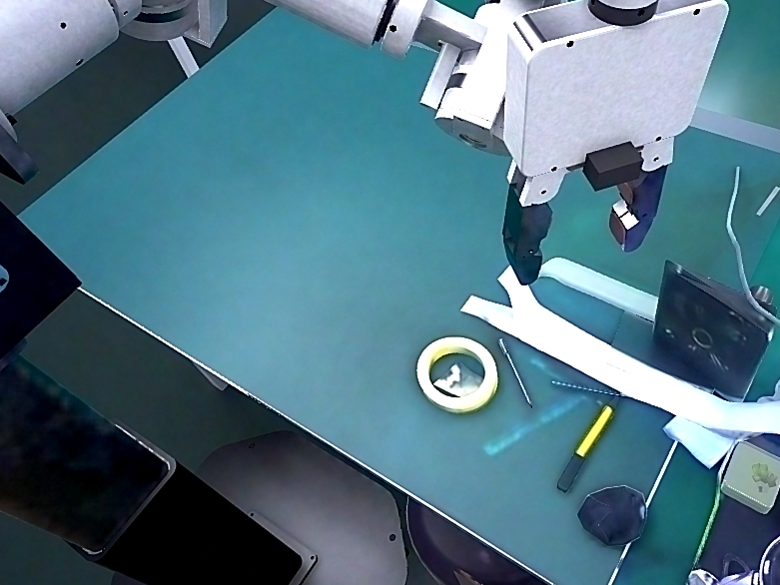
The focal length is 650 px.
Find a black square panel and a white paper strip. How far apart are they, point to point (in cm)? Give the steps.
Black square panel: pixel (730, 342), depth ≈ 76.5 cm
White paper strip: pixel (711, 429), depth ≈ 82.1 cm
Offset across the image ≈ 11.5 cm
Depth offset = 82.1 - 76.5 = 5.6 cm
Straight-line distance = √(offset across the image² + depth offset²) = √(11.5² + 5.6²) = 12.8 cm
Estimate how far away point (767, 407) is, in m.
0.762
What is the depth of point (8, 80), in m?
0.517
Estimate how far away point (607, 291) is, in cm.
96.7
